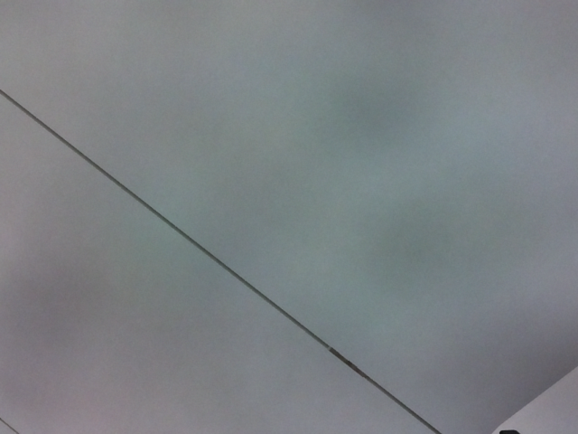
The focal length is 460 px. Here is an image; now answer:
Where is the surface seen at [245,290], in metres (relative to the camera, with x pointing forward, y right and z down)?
(0.440, -0.042, 0.071)

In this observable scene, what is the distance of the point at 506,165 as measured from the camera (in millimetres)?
346

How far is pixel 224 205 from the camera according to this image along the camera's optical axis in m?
0.42

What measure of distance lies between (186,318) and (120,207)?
0.426 ft

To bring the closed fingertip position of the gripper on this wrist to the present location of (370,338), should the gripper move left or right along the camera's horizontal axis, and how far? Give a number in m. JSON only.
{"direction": "right", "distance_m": 0.023}

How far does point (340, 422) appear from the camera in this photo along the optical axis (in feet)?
1.50

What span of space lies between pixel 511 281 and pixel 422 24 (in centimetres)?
21.3

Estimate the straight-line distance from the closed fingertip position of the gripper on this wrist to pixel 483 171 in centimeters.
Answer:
24.1

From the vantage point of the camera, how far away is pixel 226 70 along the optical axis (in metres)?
0.38

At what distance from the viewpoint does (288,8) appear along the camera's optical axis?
353 mm

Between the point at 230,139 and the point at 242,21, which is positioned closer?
the point at 242,21

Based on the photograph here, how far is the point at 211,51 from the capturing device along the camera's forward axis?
378 millimetres

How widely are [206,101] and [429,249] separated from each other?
8.92 inches

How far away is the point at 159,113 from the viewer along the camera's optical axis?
1.335 feet

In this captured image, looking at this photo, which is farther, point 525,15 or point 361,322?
point 361,322

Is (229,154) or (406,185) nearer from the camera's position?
(406,185)

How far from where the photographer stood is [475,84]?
13.20 inches

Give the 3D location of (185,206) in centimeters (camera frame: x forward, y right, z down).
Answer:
(42.9, -9.7, -1.0)

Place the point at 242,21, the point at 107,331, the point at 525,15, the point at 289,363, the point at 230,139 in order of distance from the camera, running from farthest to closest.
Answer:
the point at 107,331
the point at 289,363
the point at 230,139
the point at 242,21
the point at 525,15

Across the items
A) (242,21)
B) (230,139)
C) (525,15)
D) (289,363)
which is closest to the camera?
(525,15)

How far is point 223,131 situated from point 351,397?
28.1 centimetres

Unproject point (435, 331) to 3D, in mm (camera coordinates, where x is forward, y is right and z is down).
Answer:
(402, 129, 101)

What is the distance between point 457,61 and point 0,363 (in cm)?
60.7

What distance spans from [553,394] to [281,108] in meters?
0.33

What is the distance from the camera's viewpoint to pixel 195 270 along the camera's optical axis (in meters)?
0.45

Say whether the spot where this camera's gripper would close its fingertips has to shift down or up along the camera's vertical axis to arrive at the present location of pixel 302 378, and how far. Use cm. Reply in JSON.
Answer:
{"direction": "down", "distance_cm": 6.9}

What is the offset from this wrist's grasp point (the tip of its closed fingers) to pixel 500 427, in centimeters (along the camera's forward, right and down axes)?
(23.7, 13.8, 9.7)
